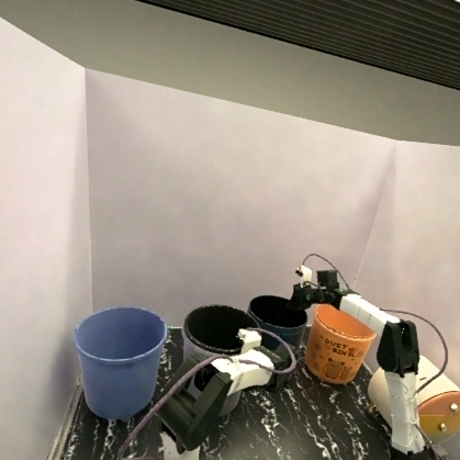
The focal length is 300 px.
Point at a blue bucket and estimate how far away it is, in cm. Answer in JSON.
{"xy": [108, 347], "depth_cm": 98.9}
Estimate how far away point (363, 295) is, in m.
1.419
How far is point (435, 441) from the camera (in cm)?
95.2
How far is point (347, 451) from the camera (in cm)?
92.7
